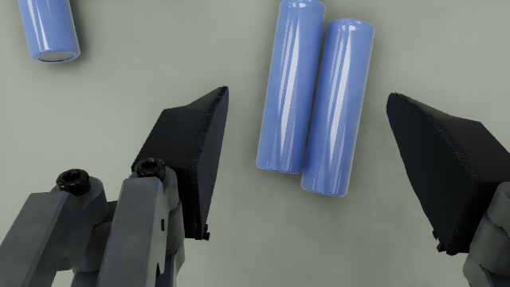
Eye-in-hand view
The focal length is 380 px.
Prompt: How far past the fingertips, in the pointing direction, is the spot at (277,30)?
Response: 2.2 cm.

Prompt: How far past the fingertips, in the pointing direction, is the light blue battery at pixel (296,34)?
Response: 1.6 cm.

Prompt: How far past the fingertips, in the pointing direction, is the spot at (284,36)?
Response: 1.7 cm.

Prompt: How far past the fingertips, in the pointing direction, is the spot at (311,13)?
Response: 2.0 cm.

Prompt: Tell me whether the spot at (277,30) is left or right of the end effector.
Response: Left.

